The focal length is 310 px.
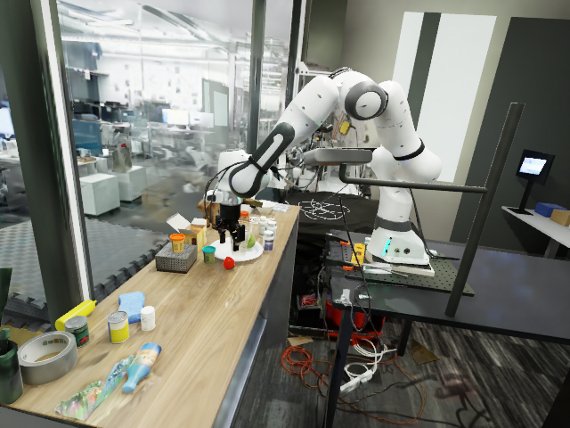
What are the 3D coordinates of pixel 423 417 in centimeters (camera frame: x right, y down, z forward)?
(81.1, 119.2, 182.7)

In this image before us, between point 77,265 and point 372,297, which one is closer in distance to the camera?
point 77,265

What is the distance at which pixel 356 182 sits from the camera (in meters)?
0.74

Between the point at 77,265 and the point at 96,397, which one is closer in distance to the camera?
the point at 96,397

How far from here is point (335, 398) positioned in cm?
138.6

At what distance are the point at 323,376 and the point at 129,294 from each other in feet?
5.18

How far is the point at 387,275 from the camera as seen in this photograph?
1.09m

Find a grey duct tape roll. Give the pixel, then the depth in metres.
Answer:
(45,344), 0.708 metres

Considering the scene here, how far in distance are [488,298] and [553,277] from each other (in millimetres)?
421

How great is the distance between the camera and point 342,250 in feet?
4.12

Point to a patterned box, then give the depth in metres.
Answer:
[169,257], 1.074 metres

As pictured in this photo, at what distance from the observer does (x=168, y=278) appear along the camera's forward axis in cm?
105.7

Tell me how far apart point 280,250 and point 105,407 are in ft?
2.73

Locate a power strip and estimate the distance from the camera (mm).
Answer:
(364, 376), 2016 mm

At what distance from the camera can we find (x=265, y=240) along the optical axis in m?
1.29

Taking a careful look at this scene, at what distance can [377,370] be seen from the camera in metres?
2.14

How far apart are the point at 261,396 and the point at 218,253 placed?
112.4 cm

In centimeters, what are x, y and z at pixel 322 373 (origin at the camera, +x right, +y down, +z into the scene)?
(25.2, 105.8, 207.5)

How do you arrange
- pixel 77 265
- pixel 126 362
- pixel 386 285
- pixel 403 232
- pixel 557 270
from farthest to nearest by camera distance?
1. pixel 557 270
2. pixel 403 232
3. pixel 386 285
4. pixel 77 265
5. pixel 126 362

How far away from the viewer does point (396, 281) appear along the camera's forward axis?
105.6cm
